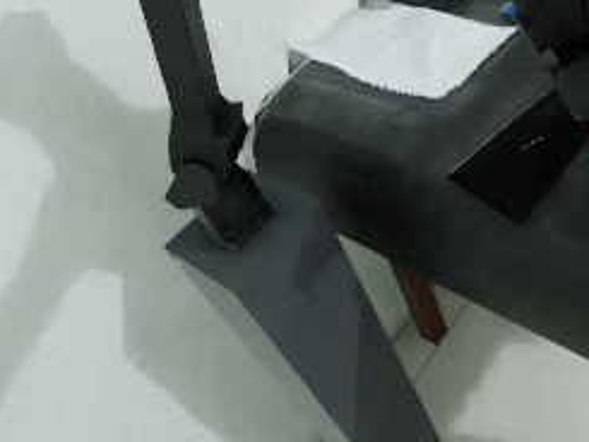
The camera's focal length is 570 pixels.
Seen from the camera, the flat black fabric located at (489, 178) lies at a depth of 59.7 centimeters.
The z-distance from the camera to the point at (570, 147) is 58.1 centimeters.
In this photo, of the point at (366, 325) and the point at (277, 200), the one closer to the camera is the point at (277, 200).
